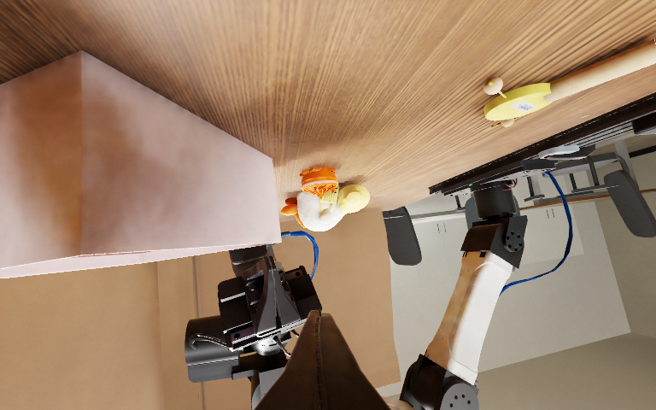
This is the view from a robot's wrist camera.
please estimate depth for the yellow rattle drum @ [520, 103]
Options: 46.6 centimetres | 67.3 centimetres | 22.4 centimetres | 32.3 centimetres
22.4 centimetres
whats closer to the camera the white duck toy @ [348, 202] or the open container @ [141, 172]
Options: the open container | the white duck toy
the open container
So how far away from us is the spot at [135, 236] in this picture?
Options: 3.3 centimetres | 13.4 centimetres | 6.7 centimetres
13.4 centimetres
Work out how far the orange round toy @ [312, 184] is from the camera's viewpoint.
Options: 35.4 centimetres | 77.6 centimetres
35.4 centimetres
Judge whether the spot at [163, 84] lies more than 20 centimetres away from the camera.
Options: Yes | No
No
